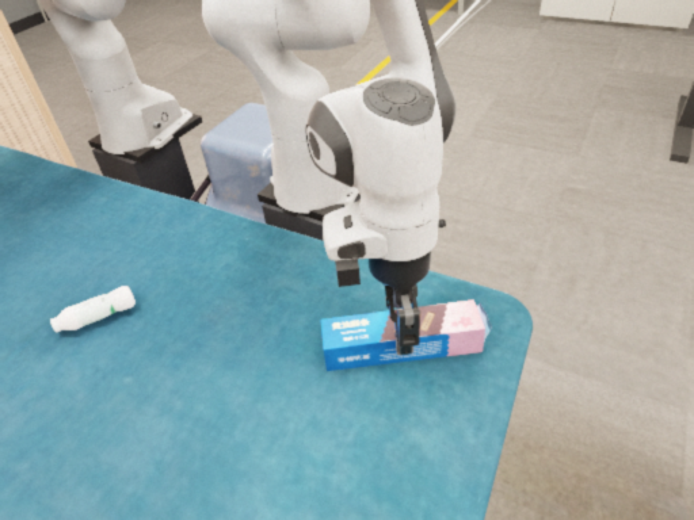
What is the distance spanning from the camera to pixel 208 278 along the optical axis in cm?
88.3

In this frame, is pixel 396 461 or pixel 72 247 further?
pixel 72 247

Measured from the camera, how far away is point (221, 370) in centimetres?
74.2

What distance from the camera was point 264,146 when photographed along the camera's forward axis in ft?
3.71

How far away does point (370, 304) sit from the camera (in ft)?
2.68

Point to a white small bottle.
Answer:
[99,306]

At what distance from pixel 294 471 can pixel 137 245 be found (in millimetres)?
537

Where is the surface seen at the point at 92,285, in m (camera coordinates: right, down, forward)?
(-0.428, 0.042, 0.890)

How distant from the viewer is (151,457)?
2.143 feet

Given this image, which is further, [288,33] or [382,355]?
[288,33]

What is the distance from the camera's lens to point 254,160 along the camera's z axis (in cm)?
113.6

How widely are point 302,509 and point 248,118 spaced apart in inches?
35.35

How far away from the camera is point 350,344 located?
0.70 meters

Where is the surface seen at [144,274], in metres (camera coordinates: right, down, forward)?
(-0.345, 0.024, 0.901)

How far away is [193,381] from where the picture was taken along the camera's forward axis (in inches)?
28.83

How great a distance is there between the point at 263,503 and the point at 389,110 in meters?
0.45

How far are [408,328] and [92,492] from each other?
0.42 meters

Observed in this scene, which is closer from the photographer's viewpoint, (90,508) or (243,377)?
(90,508)
